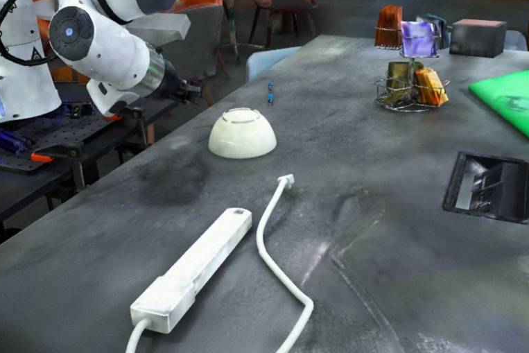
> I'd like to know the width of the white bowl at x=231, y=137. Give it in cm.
12.0 cm
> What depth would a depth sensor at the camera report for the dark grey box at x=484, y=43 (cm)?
163.6 cm
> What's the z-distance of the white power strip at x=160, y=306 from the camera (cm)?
63.9 cm
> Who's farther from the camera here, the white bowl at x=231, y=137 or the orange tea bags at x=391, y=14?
The orange tea bags
